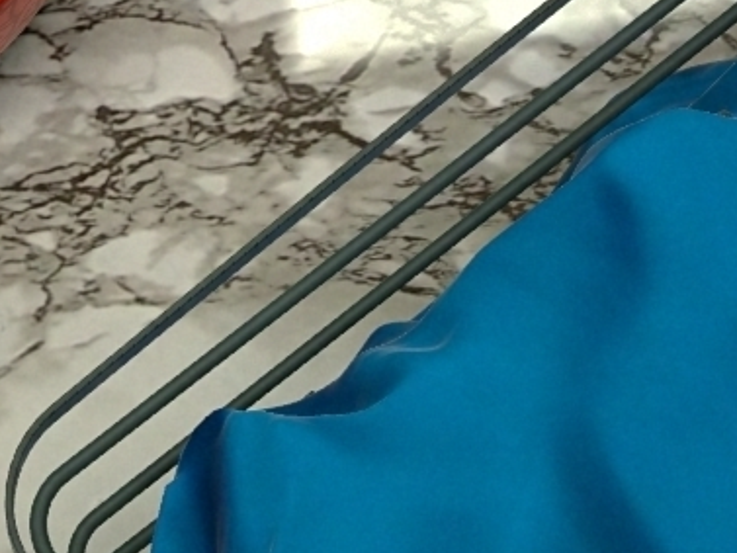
Question: what depth is the spot at pixel (702, 40) at
Answer: 896 mm

Question: For this image, determine the depth of the spot at pixel (413, 348).
Answer: 826 mm

Question: What's the camera's distance to the spot at pixel (505, 133)?
Answer: 861 mm

Question: what is distance between the spot at pixel (270, 270) and the spot at pixel (702, 40)
Answer: 123 mm

Question: Any idea how far the spot at pixel (81, 548) is from the spot at pixel (413, 348)?
Answer: 88 mm

Question: Need depth of the spot at pixel (393, 421) from the camera.
Answer: 805 mm

